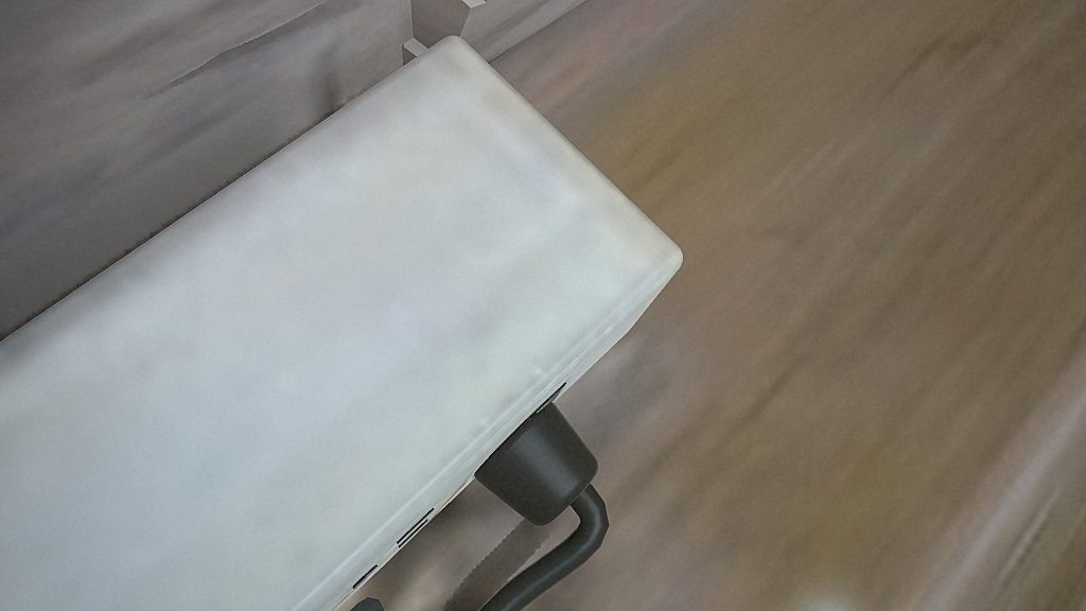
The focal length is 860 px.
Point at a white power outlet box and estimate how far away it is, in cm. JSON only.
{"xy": [266, 406], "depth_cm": 14.5}
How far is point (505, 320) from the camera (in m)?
0.157
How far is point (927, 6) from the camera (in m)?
0.270
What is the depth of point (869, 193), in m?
0.241
